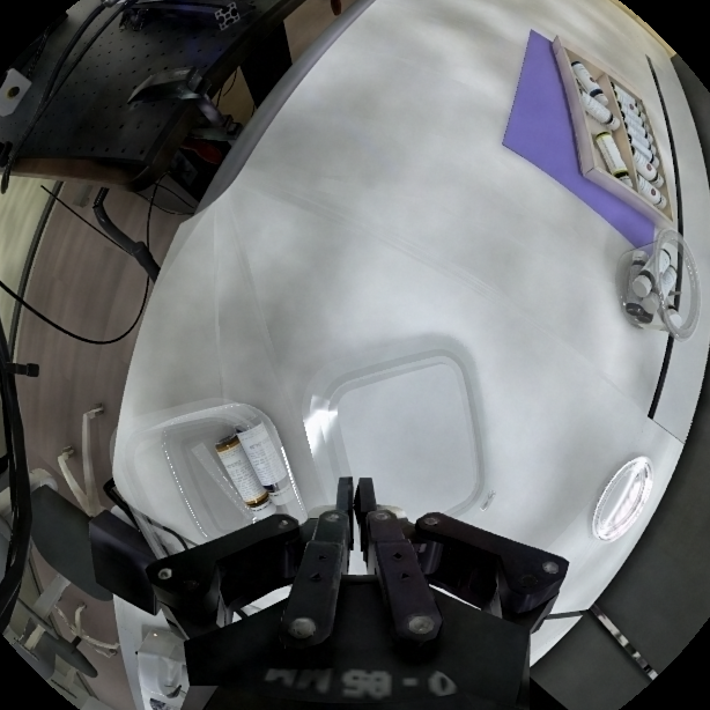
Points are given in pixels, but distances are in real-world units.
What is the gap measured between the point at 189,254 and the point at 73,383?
1.30m

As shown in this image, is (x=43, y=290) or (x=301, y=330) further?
(x=43, y=290)

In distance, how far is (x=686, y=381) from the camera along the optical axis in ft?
0.90

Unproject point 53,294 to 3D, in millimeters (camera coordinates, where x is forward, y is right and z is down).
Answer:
(904, -1380, -280)

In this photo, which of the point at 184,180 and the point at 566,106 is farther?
the point at 184,180

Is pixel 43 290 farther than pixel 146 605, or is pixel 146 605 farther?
pixel 43 290

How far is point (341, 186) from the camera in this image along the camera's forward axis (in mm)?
242

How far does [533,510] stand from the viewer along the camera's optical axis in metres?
0.27

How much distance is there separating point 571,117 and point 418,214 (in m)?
0.29

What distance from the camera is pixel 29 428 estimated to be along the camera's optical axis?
3.070ft

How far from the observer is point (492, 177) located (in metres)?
0.25

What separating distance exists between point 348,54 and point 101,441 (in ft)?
4.85

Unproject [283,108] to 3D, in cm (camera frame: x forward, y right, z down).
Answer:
(23.3, -7.0, -24.9)

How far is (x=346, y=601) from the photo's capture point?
6.3 centimetres

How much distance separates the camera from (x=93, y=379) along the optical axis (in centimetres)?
94.1

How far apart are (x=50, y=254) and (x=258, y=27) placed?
59.33 inches

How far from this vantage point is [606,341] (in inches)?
10.31

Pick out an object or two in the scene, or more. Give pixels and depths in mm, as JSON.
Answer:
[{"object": "purple sheet", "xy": [539, 128], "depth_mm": 242}, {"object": "light wooden tray", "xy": [584, 140], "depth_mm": 227}, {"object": "white vial", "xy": [229, 451], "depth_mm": 228}, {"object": "clear container", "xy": [648, 283], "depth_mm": 205}]
